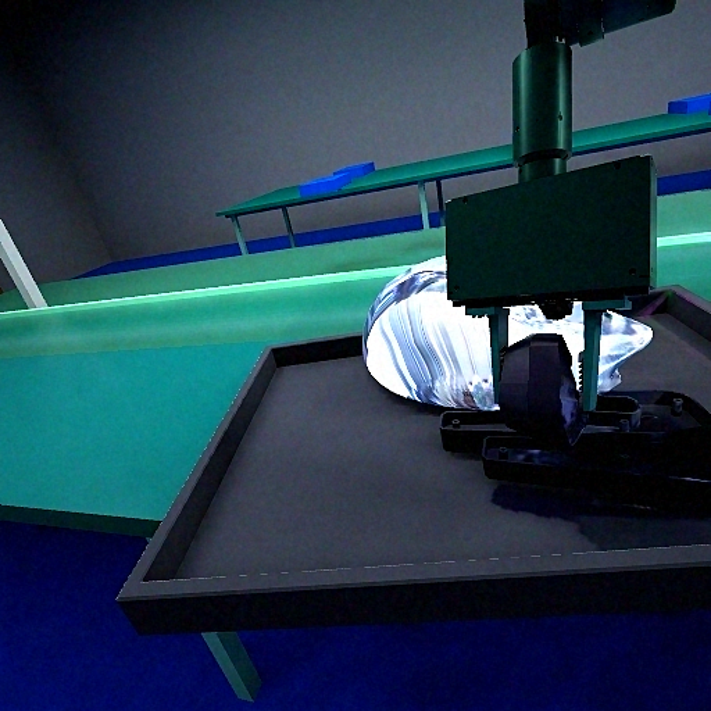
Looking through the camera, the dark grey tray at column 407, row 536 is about 386 millimeters away.
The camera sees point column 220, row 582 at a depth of 338 millimeters.
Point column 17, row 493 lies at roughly 582 millimeters from the camera.
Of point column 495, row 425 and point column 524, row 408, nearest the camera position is point column 524, row 408.
